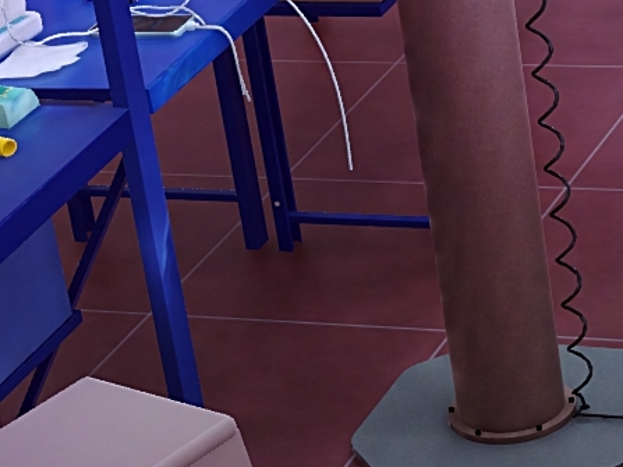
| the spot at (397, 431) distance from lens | 15.7 feet |
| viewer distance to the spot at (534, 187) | 15.0 feet |
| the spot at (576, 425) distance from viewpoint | 15.4 feet |
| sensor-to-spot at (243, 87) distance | 14.4 feet |
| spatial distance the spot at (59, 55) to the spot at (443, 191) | 2.1 feet |
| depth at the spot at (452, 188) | 14.9 feet |
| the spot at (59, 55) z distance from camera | 14.3 feet |
